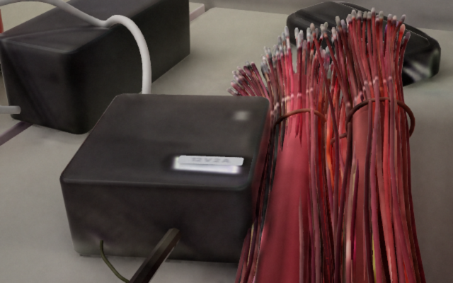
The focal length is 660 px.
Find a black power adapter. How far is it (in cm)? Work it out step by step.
Position in the image: (112, 176)
Opposite edges: (64, 168), (260, 181)
Size in the image = sqrt((260 - 64)^2 + (181 - 168)^2) = 196 px
Actual size: about 7.5 cm
Depth = focal length * actual size / size in the image = 660 * 7.5 / 196 = 25.3 cm
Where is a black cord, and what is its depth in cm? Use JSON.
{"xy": [146, 275], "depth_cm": 21.1}
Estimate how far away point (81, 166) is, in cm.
25.4
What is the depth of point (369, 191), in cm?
20.6
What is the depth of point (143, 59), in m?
0.324
